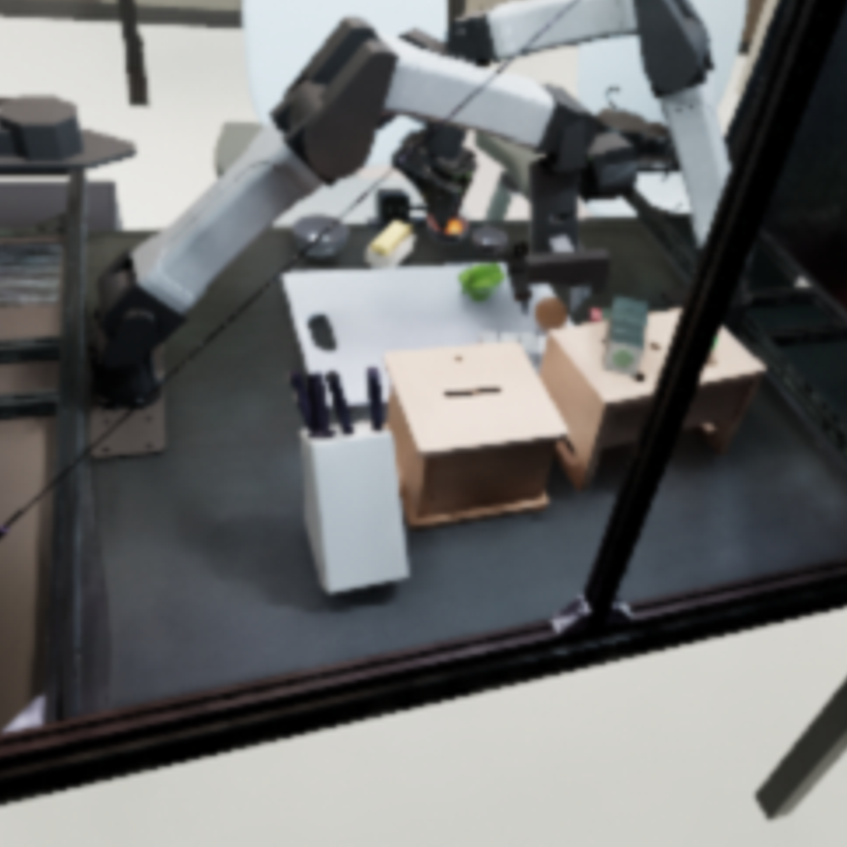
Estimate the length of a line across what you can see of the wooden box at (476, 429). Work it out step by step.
Physical size: about 17.7 cm
Edge pixels: (462, 347), (491, 517)
Apparent size = sqrt((491 - 462)^2 + (517 - 347)^2) = 172 px
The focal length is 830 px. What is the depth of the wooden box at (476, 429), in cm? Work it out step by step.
Distance = focal length * physical size / apparent size = 830 * 17.7 / 172 = 85.4 cm
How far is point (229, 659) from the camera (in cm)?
68.4
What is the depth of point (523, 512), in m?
0.851
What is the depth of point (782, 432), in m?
1.023
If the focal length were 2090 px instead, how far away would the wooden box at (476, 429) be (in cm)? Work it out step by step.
Distance = focal length * physical size / apparent size = 2090 * 17.7 / 172 = 215.1 cm
